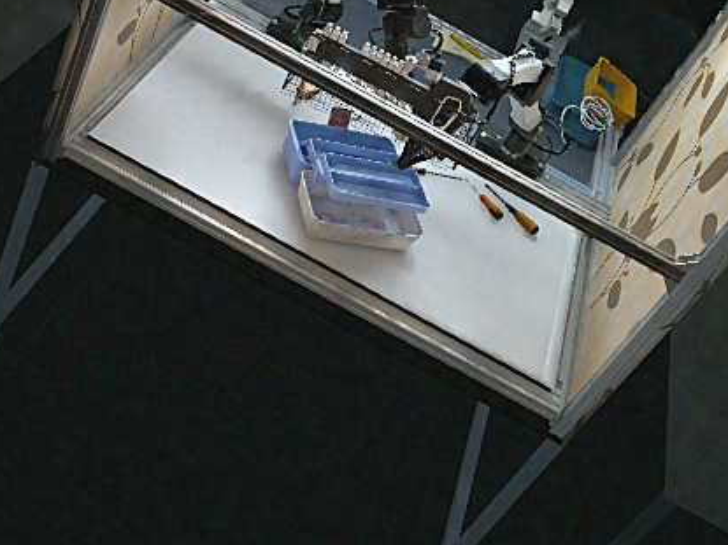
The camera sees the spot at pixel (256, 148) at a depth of 2.45 meters.
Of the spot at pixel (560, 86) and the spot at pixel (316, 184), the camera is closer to the spot at pixel (316, 184).
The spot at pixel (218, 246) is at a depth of 2.28 meters.
